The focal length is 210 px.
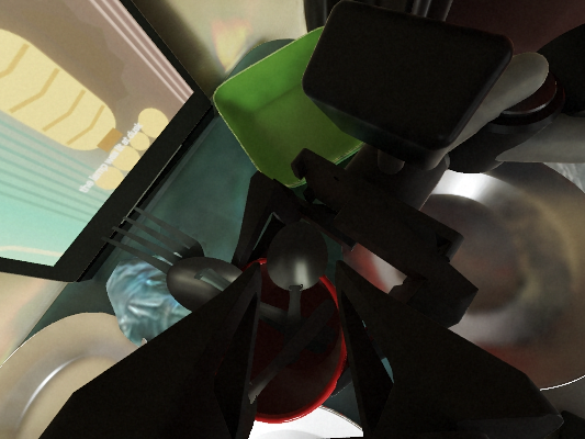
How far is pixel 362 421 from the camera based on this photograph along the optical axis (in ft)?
0.25

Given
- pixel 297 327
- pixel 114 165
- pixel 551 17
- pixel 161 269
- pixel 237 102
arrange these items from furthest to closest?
pixel 551 17
pixel 237 102
pixel 114 165
pixel 297 327
pixel 161 269

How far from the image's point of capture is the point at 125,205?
0.867ft

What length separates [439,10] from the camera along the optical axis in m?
0.45

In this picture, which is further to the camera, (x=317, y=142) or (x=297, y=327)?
(x=317, y=142)

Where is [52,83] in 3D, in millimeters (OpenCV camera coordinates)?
(-206, -117, 196)

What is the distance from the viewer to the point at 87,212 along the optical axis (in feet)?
0.78

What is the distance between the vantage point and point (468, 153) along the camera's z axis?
0.454 feet

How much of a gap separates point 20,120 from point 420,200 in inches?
12.41

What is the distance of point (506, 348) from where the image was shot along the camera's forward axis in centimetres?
14.9

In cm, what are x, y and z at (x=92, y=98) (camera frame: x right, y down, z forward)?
(-19.1, -11.8, 21.7)

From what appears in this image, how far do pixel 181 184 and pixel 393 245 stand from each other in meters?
0.29

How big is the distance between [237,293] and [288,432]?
170 millimetres

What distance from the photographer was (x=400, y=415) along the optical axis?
0.05 meters

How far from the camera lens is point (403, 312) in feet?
0.20

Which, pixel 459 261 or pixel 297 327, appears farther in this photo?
pixel 459 261

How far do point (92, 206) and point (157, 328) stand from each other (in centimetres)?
14.7
